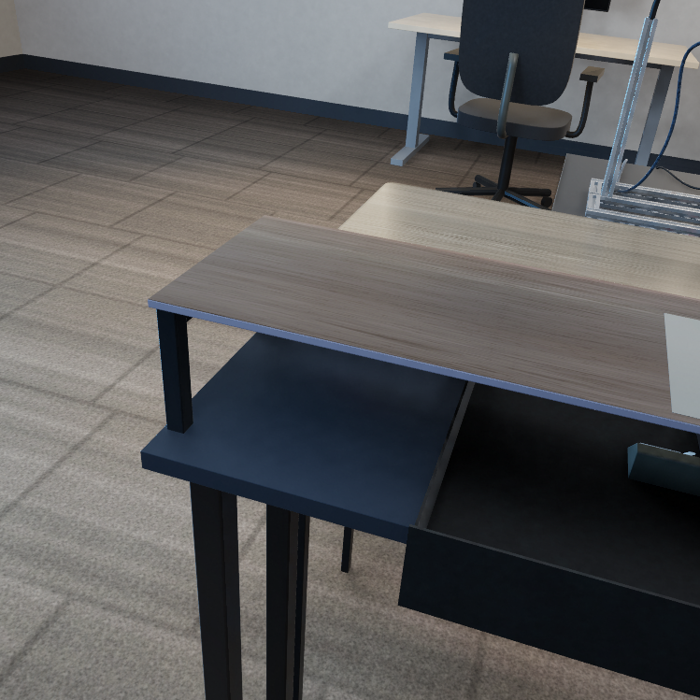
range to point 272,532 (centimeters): 82.4
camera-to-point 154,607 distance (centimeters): 129.6
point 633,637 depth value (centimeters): 39.1
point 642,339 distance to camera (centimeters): 50.8
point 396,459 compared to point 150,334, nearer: point 396,459
